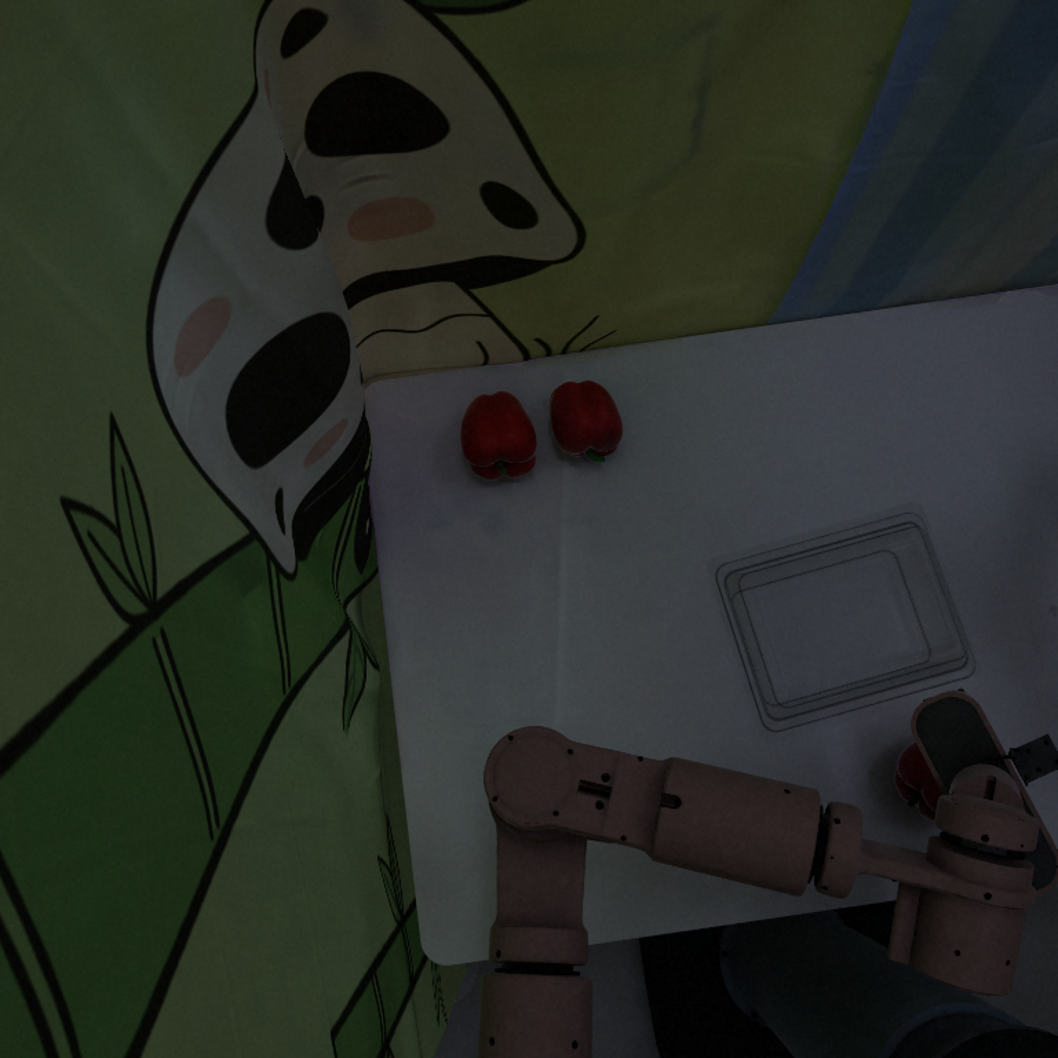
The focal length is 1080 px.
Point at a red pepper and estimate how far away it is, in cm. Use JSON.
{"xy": [582, 409], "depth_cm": 108.1}
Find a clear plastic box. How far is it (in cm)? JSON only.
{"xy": [882, 597], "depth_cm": 102.2}
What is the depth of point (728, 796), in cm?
65.9
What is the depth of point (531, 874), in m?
0.730
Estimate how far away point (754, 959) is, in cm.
151.2
